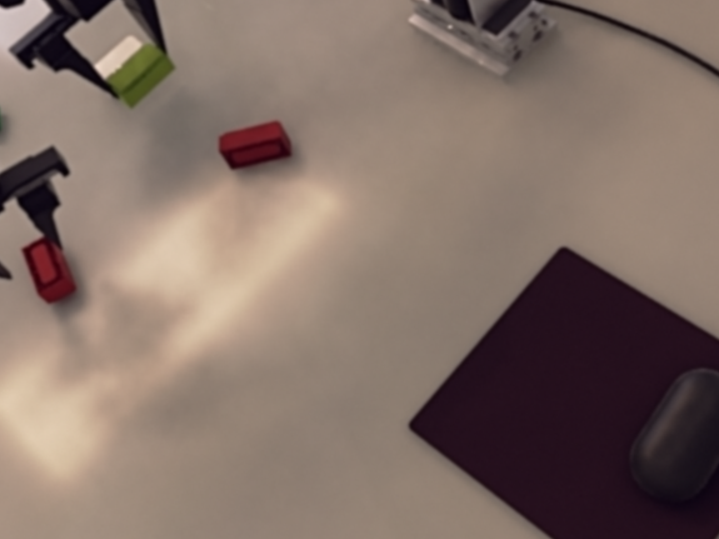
Input: Tell me the distance between the camera and the red toy brick at (48, 261). No need to be exact.
Output: I'd say 102 cm.
Input: how far away is the lime green toy brick at (136, 85) from the camera in this shot
No need to be exact.
Output: Its depth is about 107 cm.
Input: How far from the camera would you say the mouse at (690, 449) is? No need to be exact.
Output: The mouse at (690, 449) sits about 73 cm away.
Input: Roughly how far is the lime green toy brick at (136, 85) from the mouse at (690, 449) in the actual scene? No need to be exact.
Output: ~66 cm
